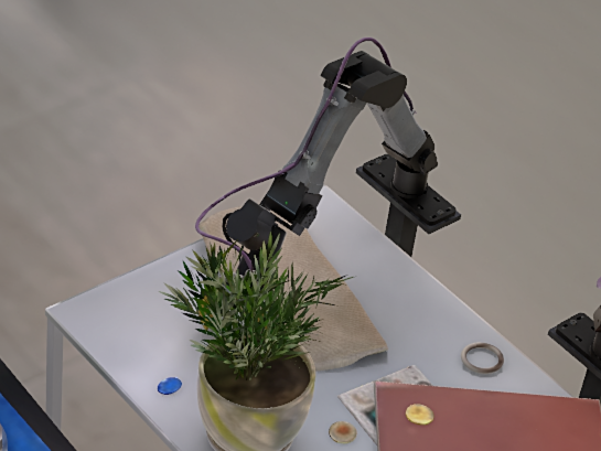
**the depth at the brown ring located at (494,367), in m? A rough figure will do.**
2.8

**What's the range from the camera to the large red book located at (496,450), in m? A rough figure will do.**
2.7

**Along the viewing direction, how far away is the green plant located at (275,376), in m? A rough figure will do.**
2.6

**The point at (571,345) is how far from the camera, in m? A rough figure will do.**
2.9

**How far back from the lens is the colourful sticker sheet located at (362,406), in m? A rough figure will do.**
2.7

**Check whether the distance from the camera to the point at (283,208) exceeds 2 m. Answer yes or no.**
Yes

